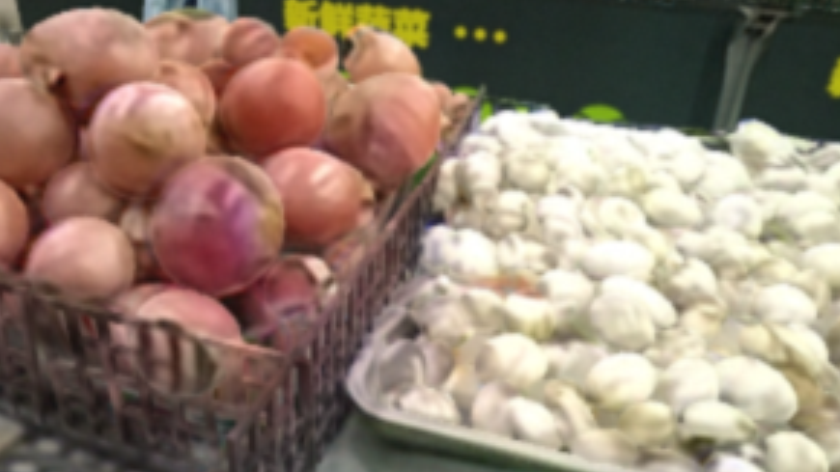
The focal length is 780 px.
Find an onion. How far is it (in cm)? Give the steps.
Position in the image: (157, 140)
Endpoints: (97, 176), (186, 98)
Span in the image = sqrt((186 - 97)**2 + (176 - 98)**2) = 118 px
Actual span ~ 8.6 cm
Depth = focal length * actual span / span in the image = 780 * 8.6 / 118 = 56.8 cm
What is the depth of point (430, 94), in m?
0.711
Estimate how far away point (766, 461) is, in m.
0.468
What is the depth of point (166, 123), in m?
0.551
